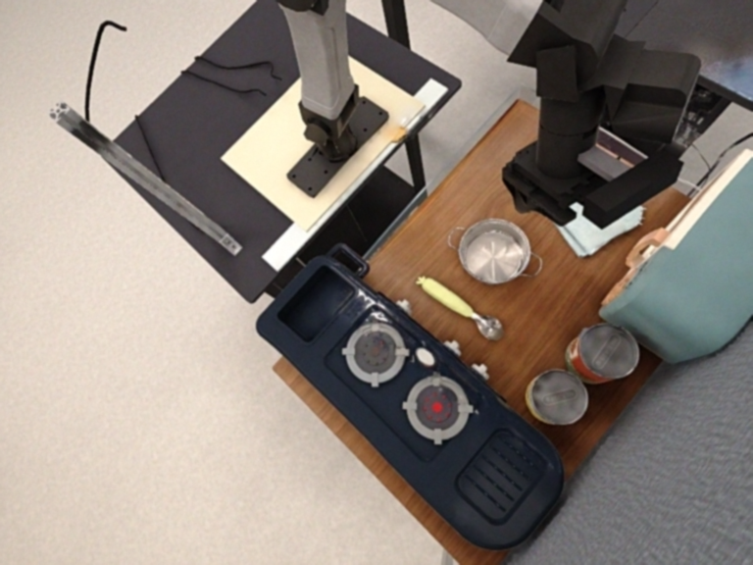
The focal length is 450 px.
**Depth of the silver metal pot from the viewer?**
68.2 centimeters.

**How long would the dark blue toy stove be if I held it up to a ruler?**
45.2 centimeters.

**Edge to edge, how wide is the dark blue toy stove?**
16.2 centimeters.

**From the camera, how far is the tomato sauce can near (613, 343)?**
54.5 centimeters.

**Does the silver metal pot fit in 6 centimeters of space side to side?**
No.

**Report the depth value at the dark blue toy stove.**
57.7 centimeters.

